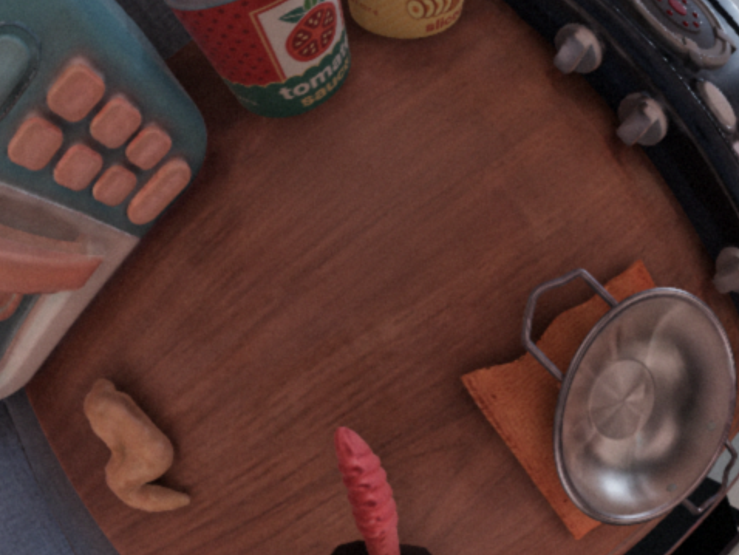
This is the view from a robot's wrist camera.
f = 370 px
How far would I have to move to get from the spot at (617,294) to the chicken wing located at (126,432) in a straight line?
Answer:
24 cm.
Tell me if the silver pan located at (654,379) is beyond 23 cm from the camera.
Answer:
Nope.
What's the camera's distance to the chicken wing located at (126,432)?
Answer:
14 cm.
need distance the silver pan located at (654,379) to the tomato sauce can located at (289,25)
Answer:
21 cm.
Guess how far the tomato sauce can located at (289,25) is from the lens.
Answer:
11 cm.
please estimate depth for the spot at (634,367)
Answer:
13 cm.
